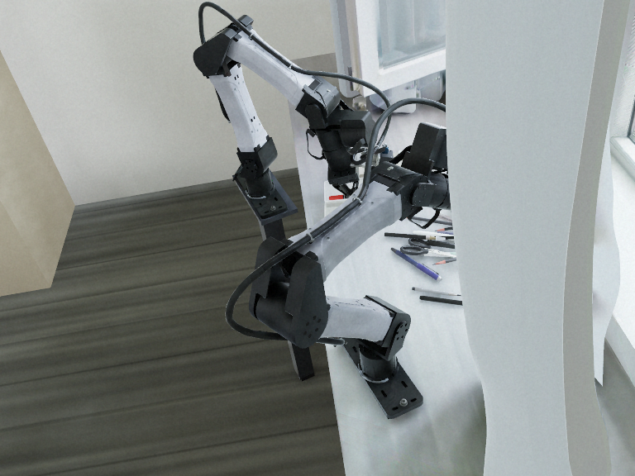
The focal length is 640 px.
What's the distance between pixel [360, 52] and the black-handled scissors at [422, 249]?
=> 53.0 cm
So how far away from us is the black-handled scissors at [422, 249] in this picture?
=> 134.3 cm
Please verify whether the lens is less than 320 cm from pixel [227, 58]. (yes/no)
=> yes
Pixel [354, 204] or pixel [360, 52]: which one is nearer the camera?
=> pixel [354, 204]
Is pixel [515, 349] further back in the scene than pixel [539, 196]? (yes/no)
=> yes
pixel [410, 258] further than 70 cm from cam
(yes/no)
=> yes
What's the distance between pixel [539, 196] and pixel [227, 58]?
=> 98.1 cm
Depth of pixel [492, 185] from the viewer?
=> 58.8 cm
